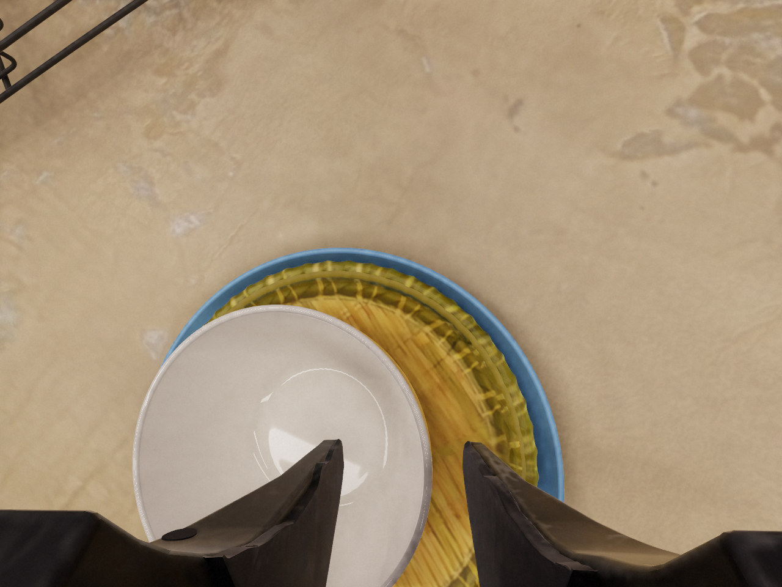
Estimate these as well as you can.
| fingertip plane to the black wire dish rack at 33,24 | 18.1cm |
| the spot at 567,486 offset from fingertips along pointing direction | 3.1cm |
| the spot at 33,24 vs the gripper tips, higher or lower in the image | higher |
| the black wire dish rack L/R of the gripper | left |
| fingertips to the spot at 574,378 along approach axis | 6.4cm |
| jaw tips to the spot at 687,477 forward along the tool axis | 2.9cm |
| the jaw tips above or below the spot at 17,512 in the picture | above |
